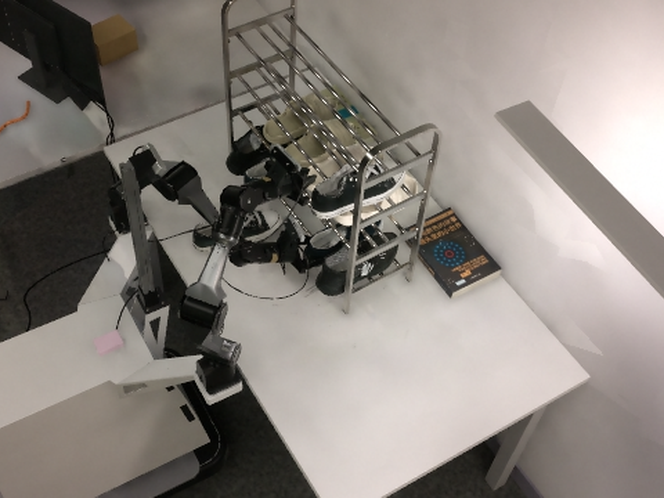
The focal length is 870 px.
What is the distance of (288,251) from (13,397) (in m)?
0.828

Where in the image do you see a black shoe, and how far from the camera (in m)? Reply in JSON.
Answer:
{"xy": [327, 275], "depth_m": 2.325}

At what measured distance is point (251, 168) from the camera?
2.545 meters

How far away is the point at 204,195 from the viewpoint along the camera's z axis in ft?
7.371

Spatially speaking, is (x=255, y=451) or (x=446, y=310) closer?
(x=446, y=310)

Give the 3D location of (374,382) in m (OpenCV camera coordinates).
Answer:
(0.110, 0.349, 2.292)

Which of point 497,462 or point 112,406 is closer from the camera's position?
point 112,406

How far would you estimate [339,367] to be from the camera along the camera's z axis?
2313 mm

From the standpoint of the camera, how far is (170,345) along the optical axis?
318.8 cm

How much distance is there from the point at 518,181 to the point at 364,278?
0.513 m

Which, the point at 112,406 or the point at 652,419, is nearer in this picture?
the point at 652,419

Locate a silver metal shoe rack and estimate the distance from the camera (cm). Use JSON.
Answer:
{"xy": [401, 168], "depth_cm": 206.8}

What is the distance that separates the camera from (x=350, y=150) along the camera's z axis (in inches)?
94.99

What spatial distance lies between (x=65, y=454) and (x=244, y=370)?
60.5 cm

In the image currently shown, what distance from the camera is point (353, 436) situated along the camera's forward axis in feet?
7.196

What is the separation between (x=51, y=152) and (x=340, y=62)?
978 millimetres

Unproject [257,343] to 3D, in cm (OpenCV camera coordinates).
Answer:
(-19.9, 25.5, 234.2)

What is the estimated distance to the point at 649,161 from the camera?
185.3 centimetres

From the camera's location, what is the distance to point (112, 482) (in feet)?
8.683
